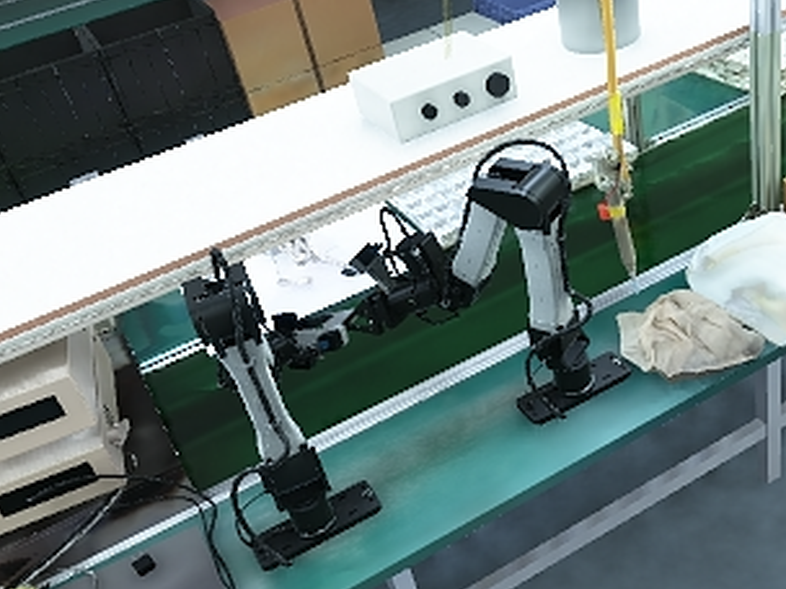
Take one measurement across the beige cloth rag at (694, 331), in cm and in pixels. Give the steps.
Physical size ≈ 20.3 cm
Endpoints: (623, 353), (734, 320)
Apparent size = √((734 - 623)² + (353 - 320)²) = 116 px
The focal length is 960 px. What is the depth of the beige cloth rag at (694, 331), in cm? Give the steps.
Depth = focal length × physical size / apparent size = 960 × 20.3 / 116 = 168.0 cm
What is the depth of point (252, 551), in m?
1.467
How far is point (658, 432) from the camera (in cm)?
259.7
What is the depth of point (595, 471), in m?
2.521
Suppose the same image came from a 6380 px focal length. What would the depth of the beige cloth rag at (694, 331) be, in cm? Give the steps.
Depth = focal length × physical size / apparent size = 6380 × 20.3 / 116 = 1116.5 cm
